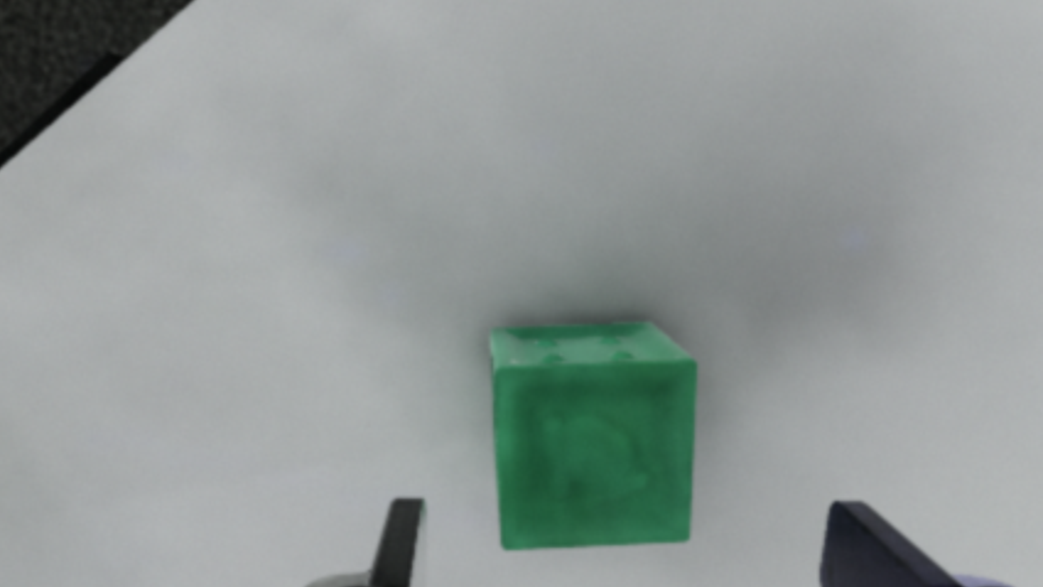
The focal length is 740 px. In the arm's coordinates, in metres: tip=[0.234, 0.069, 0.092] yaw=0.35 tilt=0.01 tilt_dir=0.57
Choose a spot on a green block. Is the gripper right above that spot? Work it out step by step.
Green block: at (622, 475)
Going straight down, the gripper lands at: (591, 457)
Offset right in the image: about 0.009 m
Offset up in the image: about -0.005 m
Image right, in the arm's axes = (cos(yaw), sin(yaw)) = (cos(0.35), sin(0.35)) = (0.939, 0.343)
Image up, in the arm's axes = (-sin(yaw), cos(yaw)) = (-0.343, 0.939)
Move = offset right * image right + offset up * image up = 0.009 * (0.939, 0.343) + (-0.005) * (-0.343, 0.939) = (0.010, -0.002) m
Target = tip + move = (0.234, 0.069) + (0.010, -0.002) = (0.244, 0.067) m
Length of the move = sqrt(0.010^2 + (-0.002)^2) = 0.010 m
Lined up (within 0.02 m)? 0.010 < 0.02, so yes
